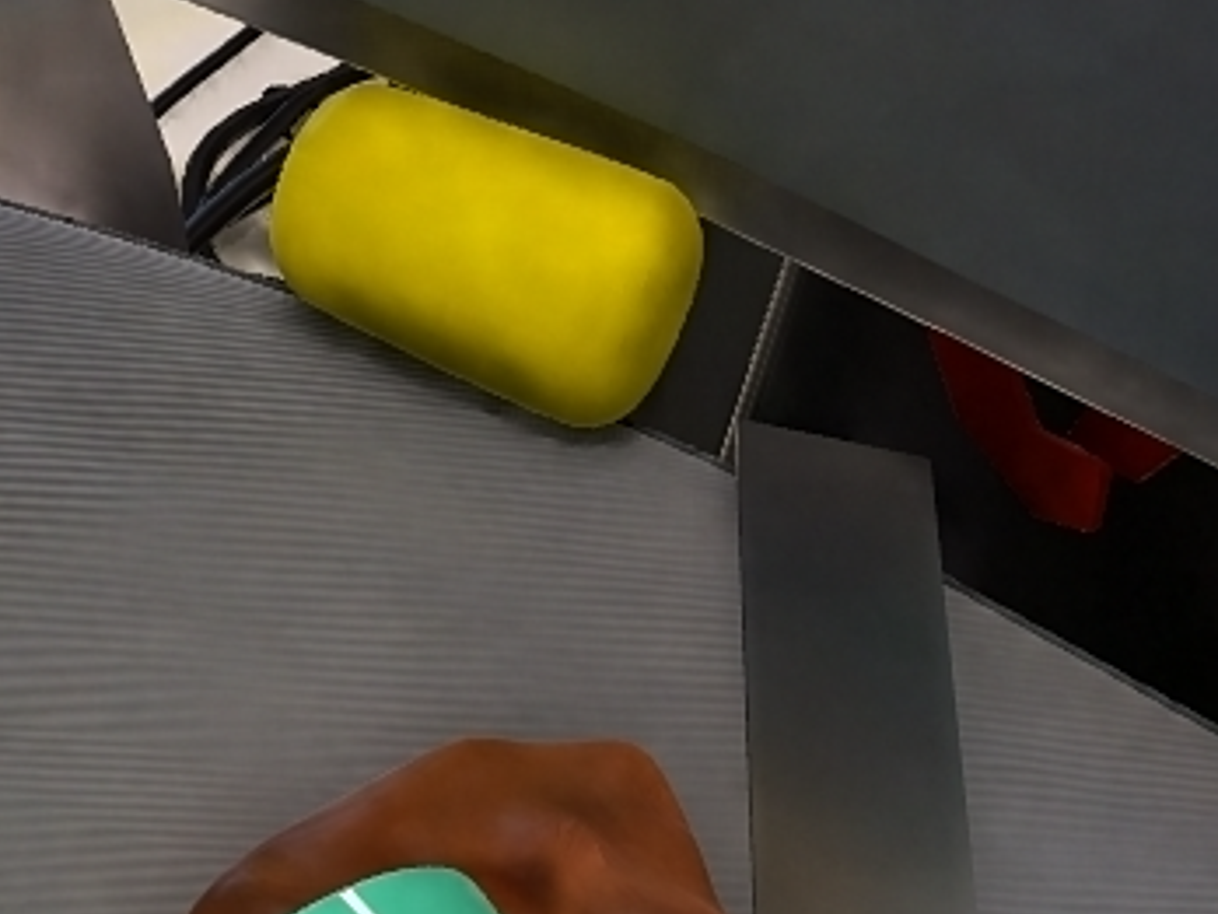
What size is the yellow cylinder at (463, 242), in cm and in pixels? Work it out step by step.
True size ≈ 5.3 cm
Endpoints: (284, 170), (681, 329)
Size in the image = √((681 − 284)² + (329 − 170)²) = 428 px
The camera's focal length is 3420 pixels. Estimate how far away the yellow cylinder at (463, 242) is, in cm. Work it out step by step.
Distance from the camera = focal length × true size ÷ size in the image = 3420 × 5.3 ÷ 428 = 42.4 cm
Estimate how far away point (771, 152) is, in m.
0.419
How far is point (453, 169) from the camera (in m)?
0.421
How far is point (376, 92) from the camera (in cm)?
42.8
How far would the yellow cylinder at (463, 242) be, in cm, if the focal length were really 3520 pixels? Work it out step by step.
Distance from the camera = focal length × true size ÷ size in the image = 3520 × 5.3 ÷ 428 = 43.6 cm
